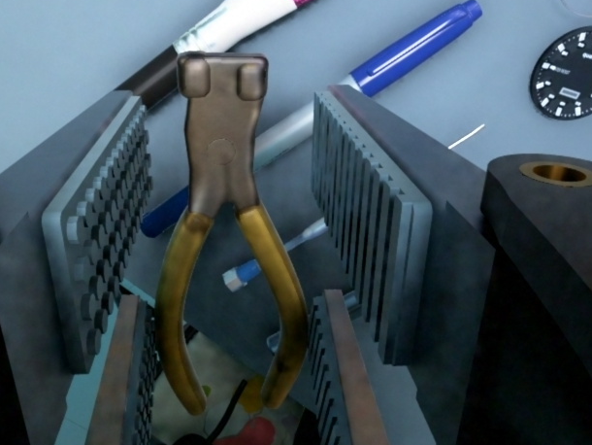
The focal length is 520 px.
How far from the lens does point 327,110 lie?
0.095m

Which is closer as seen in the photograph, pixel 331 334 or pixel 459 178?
pixel 459 178

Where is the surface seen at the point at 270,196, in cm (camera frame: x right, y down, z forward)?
(-1.0, -1.0, 19.8)

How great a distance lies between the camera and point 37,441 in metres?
0.050

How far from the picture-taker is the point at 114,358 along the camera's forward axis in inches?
4.80

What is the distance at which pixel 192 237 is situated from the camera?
0.127 m

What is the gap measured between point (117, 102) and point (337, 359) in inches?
3.08

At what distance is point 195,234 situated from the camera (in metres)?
0.126

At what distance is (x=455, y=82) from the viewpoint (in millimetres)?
185

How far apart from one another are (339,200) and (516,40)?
0.412 ft

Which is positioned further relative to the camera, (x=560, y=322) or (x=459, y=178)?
(x=459, y=178)

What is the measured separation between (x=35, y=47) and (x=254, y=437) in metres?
0.712

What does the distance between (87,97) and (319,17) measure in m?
0.082

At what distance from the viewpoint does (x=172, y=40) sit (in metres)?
0.163

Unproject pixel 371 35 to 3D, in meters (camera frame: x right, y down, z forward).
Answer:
(0.024, -0.061, 0.172)

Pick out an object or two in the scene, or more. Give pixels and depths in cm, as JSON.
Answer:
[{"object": "pliers", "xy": [222, 101], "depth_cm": 11.2}, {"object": "black watch dial", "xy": [577, 92], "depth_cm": 19.1}, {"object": "pink bristled brush", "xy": [232, 20], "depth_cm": 15.1}]

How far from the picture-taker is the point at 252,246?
132mm

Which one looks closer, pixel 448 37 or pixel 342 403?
pixel 342 403
